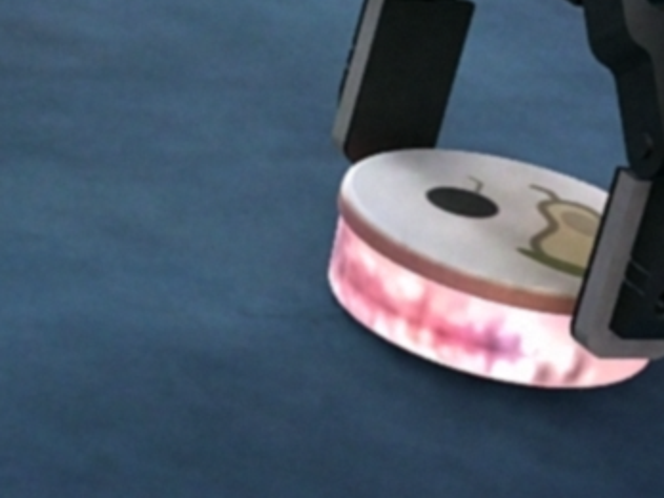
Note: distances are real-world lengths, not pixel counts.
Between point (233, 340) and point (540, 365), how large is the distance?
61 millimetres

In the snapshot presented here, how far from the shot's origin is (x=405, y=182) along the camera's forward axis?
3.209ft

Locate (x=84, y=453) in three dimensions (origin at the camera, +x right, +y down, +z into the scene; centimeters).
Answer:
(-4.5, 3.7, 87.4)

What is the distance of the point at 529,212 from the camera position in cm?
97.9

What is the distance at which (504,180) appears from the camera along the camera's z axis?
39.09 inches

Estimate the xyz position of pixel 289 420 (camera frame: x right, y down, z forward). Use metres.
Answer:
(-0.008, 0.032, 0.910)

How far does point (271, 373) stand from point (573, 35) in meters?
0.26

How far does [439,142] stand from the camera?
1.07 metres

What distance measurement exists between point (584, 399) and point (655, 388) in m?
0.02

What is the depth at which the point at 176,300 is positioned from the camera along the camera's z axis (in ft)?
3.12

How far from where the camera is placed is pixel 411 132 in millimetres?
1001

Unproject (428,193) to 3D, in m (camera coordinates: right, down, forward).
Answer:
(0.020, -0.011, 0.975)

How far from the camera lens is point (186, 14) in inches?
43.81

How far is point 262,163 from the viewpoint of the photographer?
3.393ft

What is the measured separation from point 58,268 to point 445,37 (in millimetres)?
100

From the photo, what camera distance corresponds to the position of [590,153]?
3.575 feet
